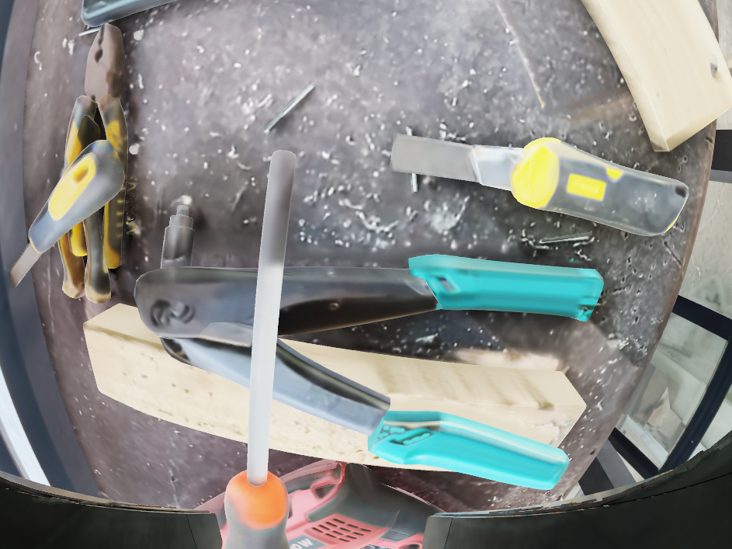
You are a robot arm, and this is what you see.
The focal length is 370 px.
<question>how far left right up down to get on the orange grey screwdriver at (261,515)
In mm, please. Just the number. Positive means right and up.</question>
<answer>-17, -14</answer>
<question>Lateral offset direction of the spot at pixel (351,369) relative to the TCP: left or right?</question>
<answer>right</answer>
<question>Give the sideways, vertical and forward/back distances from the fingertips to the short wooden block at (659,26). In mm, please. Just the number. Count right and up and forward as positive.</question>
<answer>205, 198, 75</answer>
<question>Does the spot at pixel (478,408) lie on the left-hand or right-hand side of the gripper?</question>
<answer>right</answer>
<question>Tool tip moves 200 millimetres along its heading. Still short of the spot at pixel (351,369) afterwards?</question>
<answer>No</answer>
